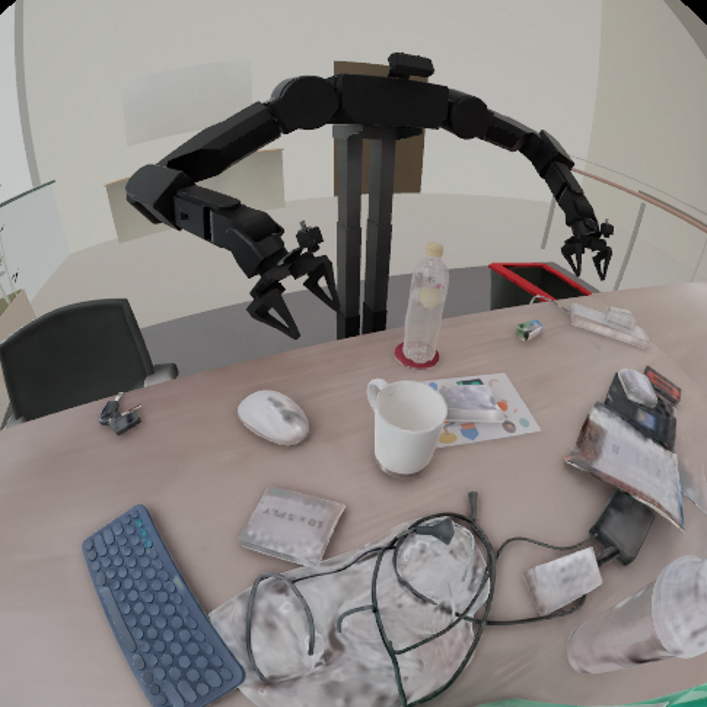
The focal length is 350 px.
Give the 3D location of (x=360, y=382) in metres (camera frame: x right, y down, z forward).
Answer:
(0.013, 0.051, 0.613)

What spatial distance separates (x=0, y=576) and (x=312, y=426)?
57.8cm

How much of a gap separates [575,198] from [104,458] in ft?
3.796

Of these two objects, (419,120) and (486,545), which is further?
(419,120)

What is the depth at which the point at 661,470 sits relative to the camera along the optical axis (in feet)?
1.344

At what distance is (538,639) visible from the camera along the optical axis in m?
0.265

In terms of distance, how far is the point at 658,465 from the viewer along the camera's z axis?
42.0 centimetres

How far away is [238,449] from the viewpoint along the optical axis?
0.488m

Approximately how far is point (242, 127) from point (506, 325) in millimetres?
721

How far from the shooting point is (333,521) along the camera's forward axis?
1.272 ft

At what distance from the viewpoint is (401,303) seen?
239.7 cm

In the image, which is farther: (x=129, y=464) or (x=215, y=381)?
(x=215, y=381)

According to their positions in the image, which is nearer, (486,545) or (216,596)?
(216,596)

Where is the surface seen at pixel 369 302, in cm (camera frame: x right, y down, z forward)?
(5.1, -16.4, 112.5)

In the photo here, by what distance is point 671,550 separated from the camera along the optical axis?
319mm

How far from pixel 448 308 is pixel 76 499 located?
2324 millimetres

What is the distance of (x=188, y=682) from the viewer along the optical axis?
0.215 metres
